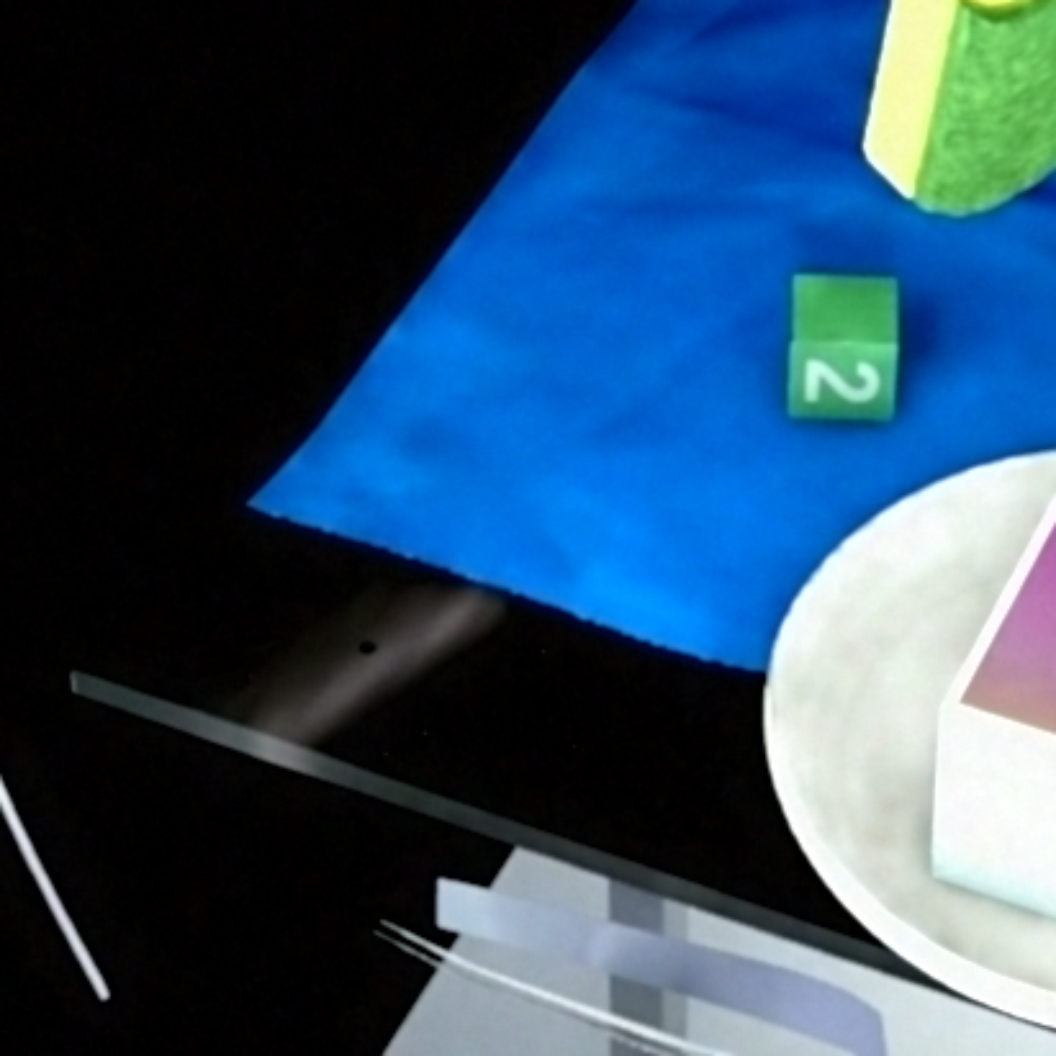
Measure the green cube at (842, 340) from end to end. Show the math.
True size ≈ 4.0 cm
Endpoints: (840, 418), (845, 277)
Size in pixels = sqrt((845 - 840)^2 + (418 - 277)^2) = 141 px
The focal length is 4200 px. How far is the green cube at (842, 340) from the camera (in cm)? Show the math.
Distance from the camera = focal length * true size / size in pixels = 4200 * 4.0 / 141 = 119.1 cm
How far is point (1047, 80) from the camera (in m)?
1.089
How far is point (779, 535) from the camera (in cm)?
116.8
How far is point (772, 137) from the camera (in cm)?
130.1
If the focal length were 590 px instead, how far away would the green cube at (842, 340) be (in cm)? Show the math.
Distance from the camera = focal length * true size / size in pixels = 590 * 4.0 / 141 = 16.7 cm
